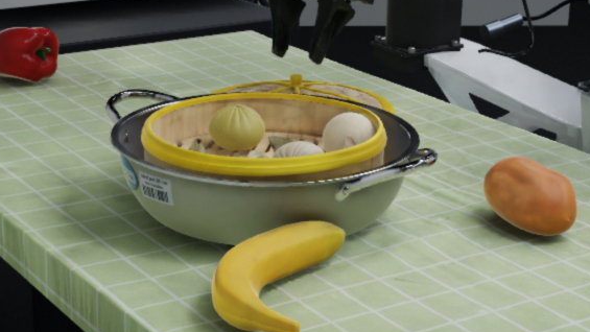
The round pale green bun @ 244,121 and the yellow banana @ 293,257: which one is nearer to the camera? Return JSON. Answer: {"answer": "yellow banana"}
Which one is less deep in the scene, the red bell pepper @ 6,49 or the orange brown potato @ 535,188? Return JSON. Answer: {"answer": "orange brown potato"}
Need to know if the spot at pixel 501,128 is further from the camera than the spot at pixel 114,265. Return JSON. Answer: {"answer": true}
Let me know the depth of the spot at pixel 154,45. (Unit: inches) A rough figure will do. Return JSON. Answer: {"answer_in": 71}
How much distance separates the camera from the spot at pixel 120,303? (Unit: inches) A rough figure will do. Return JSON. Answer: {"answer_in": 40}
